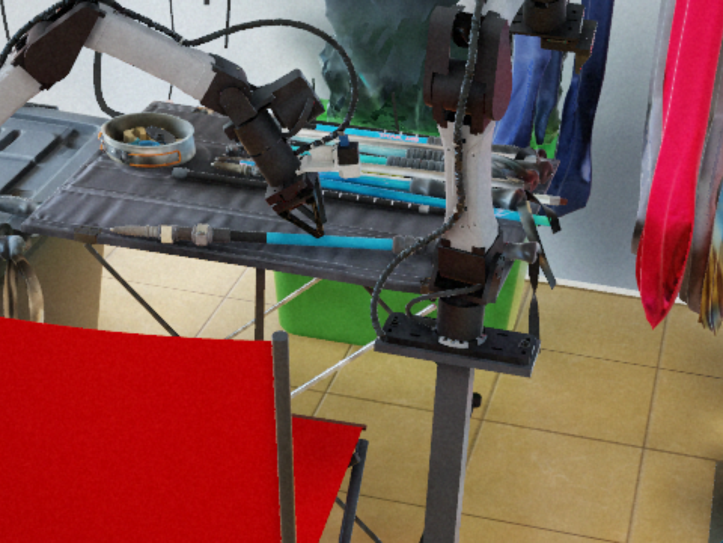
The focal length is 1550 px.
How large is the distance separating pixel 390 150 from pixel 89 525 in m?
1.107

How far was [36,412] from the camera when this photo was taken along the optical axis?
1.555 metres

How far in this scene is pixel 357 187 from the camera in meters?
2.467

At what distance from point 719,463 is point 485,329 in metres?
0.868

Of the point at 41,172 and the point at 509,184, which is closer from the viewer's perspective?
the point at 509,184

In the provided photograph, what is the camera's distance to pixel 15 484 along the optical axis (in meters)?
1.637

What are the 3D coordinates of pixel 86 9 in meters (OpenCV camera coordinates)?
(-0.363, -0.345, 2.056)

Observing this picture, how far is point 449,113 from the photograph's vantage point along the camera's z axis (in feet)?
6.158

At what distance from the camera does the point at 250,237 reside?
228.8 centimetres

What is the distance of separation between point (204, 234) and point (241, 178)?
0.749 feet

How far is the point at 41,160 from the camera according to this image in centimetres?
277.3

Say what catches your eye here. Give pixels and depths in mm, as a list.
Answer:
- blue hiking pole (518, 196): 2429 mm

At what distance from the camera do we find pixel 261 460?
5.138 feet

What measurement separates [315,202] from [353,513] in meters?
0.462

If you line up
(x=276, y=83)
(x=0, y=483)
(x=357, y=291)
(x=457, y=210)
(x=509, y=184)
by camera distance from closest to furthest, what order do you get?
(x=0, y=483) < (x=457, y=210) < (x=276, y=83) < (x=509, y=184) < (x=357, y=291)

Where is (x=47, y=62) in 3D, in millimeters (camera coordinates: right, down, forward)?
(-419, -279, 2080)

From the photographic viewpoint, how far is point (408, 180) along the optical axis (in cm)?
251.0

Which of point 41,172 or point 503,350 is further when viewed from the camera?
point 41,172
